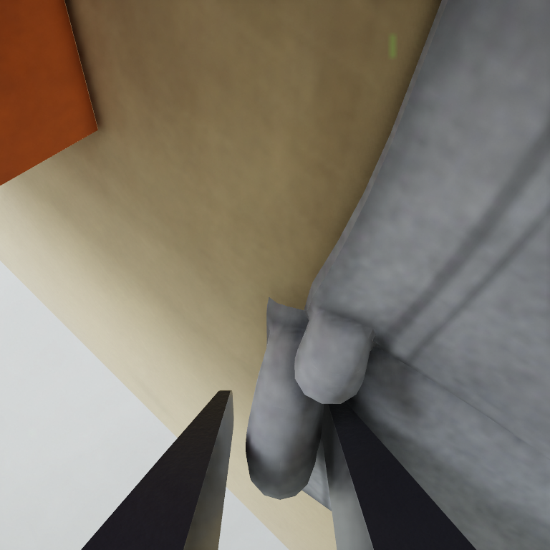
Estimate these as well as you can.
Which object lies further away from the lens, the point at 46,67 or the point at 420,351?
the point at 46,67
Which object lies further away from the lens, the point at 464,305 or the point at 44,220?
the point at 44,220
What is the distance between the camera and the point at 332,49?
0.070 m
